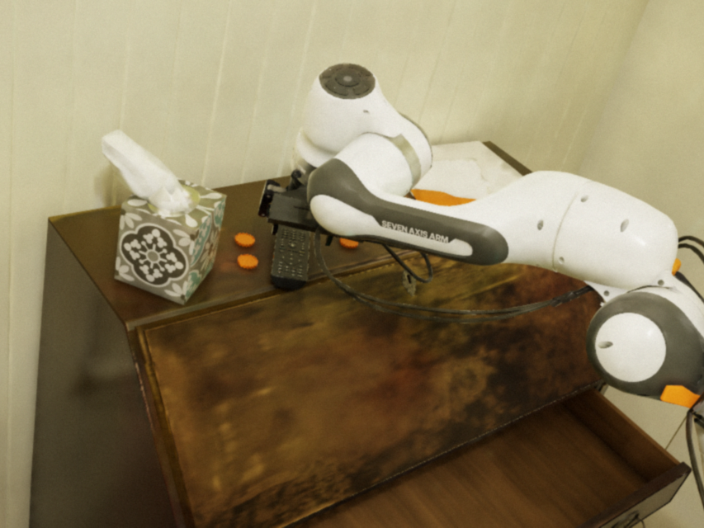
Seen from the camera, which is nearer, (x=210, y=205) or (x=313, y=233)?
(x=210, y=205)

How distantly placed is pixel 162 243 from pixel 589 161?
1430 mm

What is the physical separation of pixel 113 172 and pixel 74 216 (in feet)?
0.31

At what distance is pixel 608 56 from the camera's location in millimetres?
2113

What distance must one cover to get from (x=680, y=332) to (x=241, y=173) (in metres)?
0.92

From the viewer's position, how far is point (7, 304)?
4.675 ft

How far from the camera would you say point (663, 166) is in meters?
2.13

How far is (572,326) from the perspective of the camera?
172.7 cm

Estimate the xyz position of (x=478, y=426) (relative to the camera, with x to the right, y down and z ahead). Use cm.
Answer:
(22.0, 28.4, 154.0)

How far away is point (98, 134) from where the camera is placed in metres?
1.34

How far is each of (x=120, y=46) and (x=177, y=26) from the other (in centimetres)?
9.4

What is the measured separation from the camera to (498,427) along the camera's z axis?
1574 millimetres

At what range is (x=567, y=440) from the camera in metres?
1.77

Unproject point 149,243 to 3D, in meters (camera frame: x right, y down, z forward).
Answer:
(-0.279, -0.028, 1.217)

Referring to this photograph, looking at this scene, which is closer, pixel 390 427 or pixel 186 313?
pixel 186 313

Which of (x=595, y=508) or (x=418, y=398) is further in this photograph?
(x=595, y=508)

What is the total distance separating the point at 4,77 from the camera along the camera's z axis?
1198 mm
